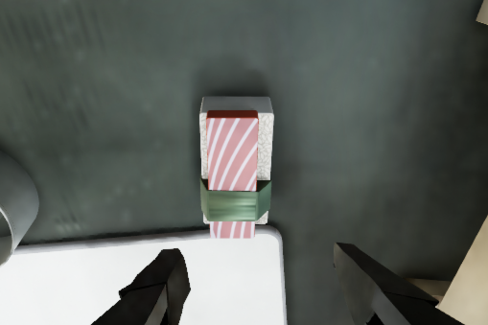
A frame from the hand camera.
Along the direction of approach, how far does the metal biscuit cutter at (x=11, y=182) lie ahead of the tips?
approximately 2.6in
Which way must you shift to be aligned with the metal biscuit cutter at (x=11, y=182): left or right?
left
In the direction the fingers point, how far is the surface at (x=174, y=213) ahead of the jaws?
approximately 3.4in
Which side of the fingers is the surface at (x=174, y=213) on, and how far over?
left 1.9in
